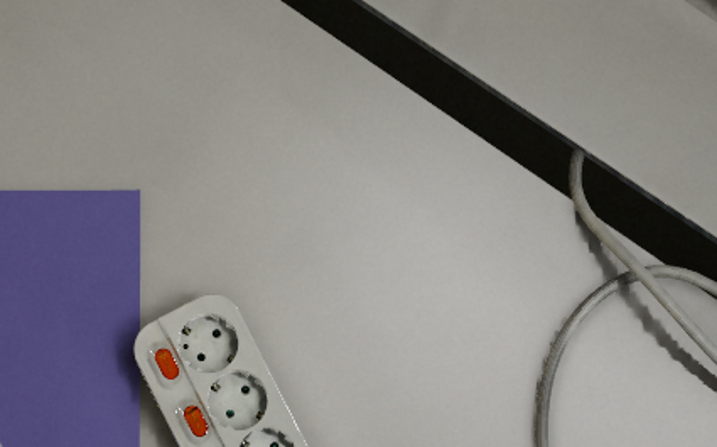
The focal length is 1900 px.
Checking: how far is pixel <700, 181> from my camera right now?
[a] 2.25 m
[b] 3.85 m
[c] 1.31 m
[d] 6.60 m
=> c
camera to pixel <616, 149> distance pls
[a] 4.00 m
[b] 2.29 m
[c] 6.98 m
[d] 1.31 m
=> d
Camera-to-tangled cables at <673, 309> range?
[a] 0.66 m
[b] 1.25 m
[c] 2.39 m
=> b
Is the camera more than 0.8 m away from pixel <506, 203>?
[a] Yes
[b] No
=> a
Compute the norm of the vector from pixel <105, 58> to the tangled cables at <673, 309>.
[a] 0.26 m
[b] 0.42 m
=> b
